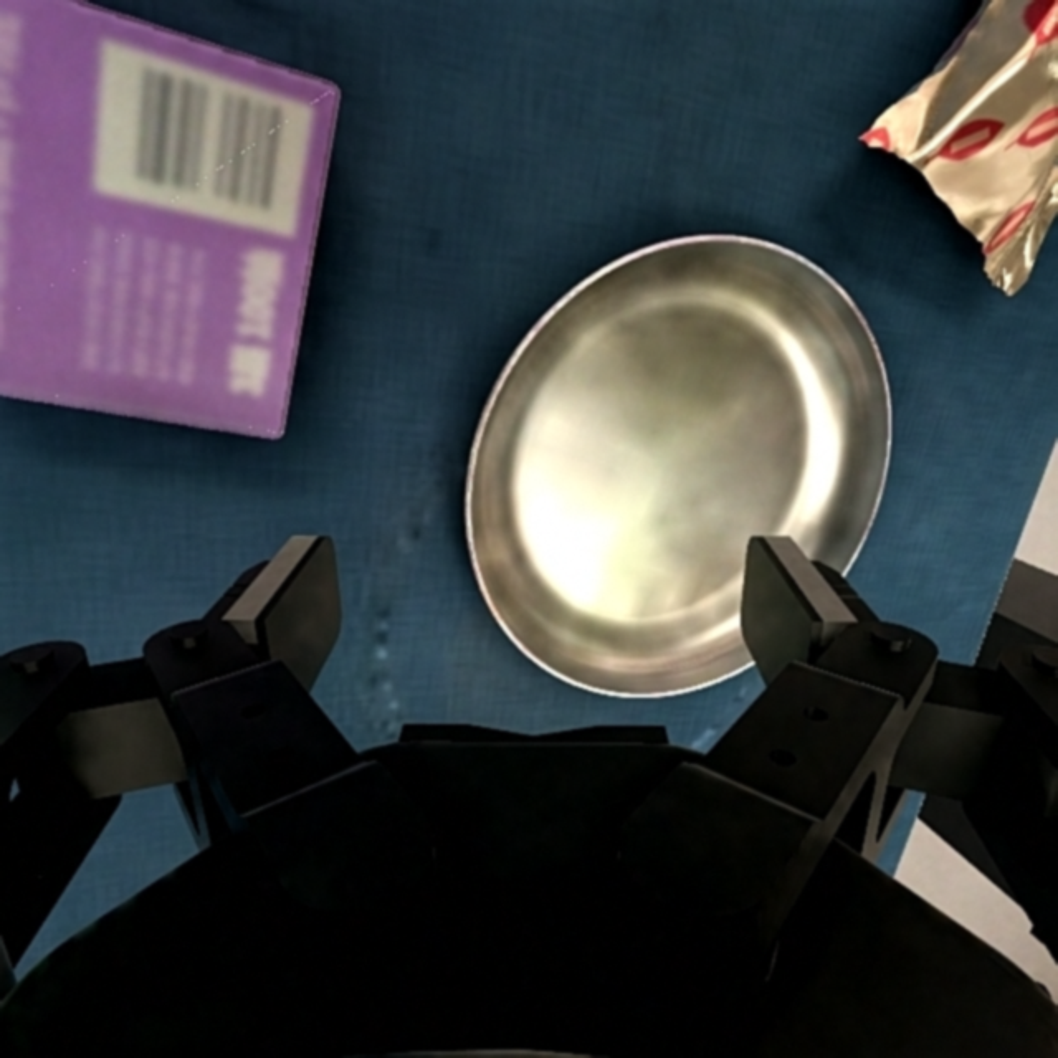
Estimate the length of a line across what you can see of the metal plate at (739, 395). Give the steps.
Real size ~ 13.7 cm
Edges: (504, 631), (847, 294)
Size in the image = sqrt((847 - 504)**2 + (631 - 294)**2) = 481 px
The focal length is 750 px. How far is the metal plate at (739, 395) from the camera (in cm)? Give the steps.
Depth = focal length * real size / size in the image = 750 * 13.7 / 481 = 21.4 cm
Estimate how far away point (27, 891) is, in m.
0.087
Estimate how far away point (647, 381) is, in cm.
21.7
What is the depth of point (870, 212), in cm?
22.5
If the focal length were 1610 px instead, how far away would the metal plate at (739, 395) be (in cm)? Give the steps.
Depth = focal length * real size / size in the image = 1610 * 13.7 / 481 = 45.9 cm
